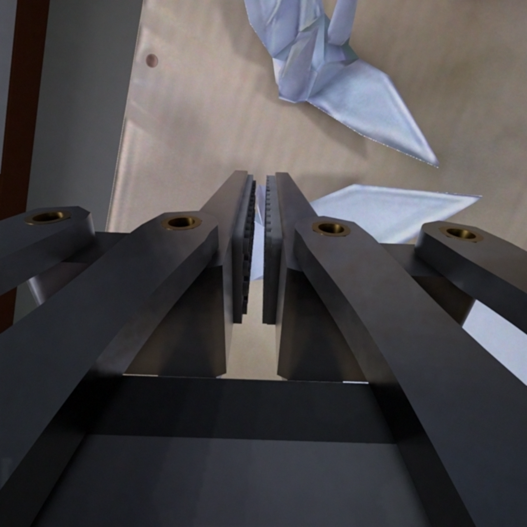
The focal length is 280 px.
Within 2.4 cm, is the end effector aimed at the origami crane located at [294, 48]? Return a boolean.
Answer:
False
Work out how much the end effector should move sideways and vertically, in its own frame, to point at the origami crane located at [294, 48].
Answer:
Right 1.4 cm / up 5.2 cm
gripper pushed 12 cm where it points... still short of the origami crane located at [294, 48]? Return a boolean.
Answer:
False
